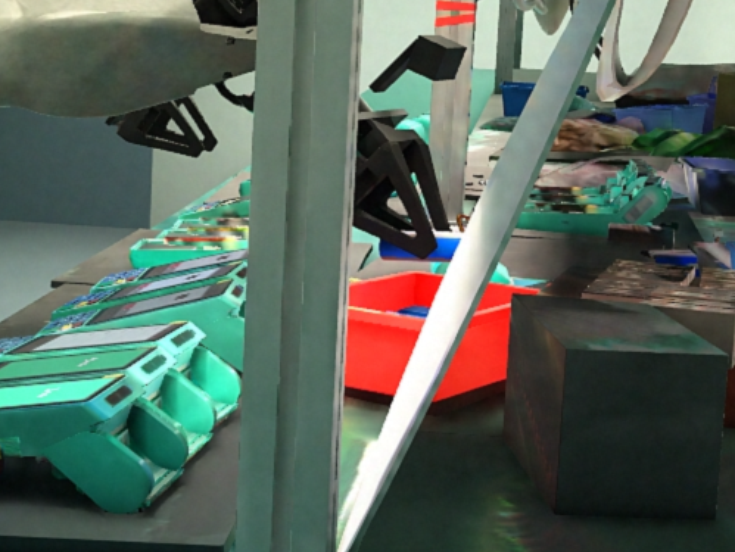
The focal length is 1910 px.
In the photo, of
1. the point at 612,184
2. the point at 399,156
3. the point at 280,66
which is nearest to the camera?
the point at 280,66

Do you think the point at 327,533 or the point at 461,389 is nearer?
the point at 327,533

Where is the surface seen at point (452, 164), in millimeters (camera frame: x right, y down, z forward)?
(90, -118, 2017)

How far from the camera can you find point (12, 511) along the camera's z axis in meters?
0.99

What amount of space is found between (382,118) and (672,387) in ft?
1.20

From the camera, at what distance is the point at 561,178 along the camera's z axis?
2426 mm

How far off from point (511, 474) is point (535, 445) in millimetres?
30

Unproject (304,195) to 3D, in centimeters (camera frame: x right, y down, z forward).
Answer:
(-2.6, -3.4, 79.9)

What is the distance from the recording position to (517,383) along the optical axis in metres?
1.16

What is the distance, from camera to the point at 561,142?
306.7cm

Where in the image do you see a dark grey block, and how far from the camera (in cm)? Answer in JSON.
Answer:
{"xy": [631, 373], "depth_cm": 102.5}

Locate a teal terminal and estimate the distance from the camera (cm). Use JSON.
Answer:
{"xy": [134, 462], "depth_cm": 98.8}

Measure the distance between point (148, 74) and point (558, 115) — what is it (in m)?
0.53

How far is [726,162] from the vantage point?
2.50 m

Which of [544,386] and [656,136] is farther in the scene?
[656,136]

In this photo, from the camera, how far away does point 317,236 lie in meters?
0.80

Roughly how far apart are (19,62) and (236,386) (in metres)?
0.26

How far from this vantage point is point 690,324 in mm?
1177

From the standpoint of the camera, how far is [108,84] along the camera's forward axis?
4.246 ft
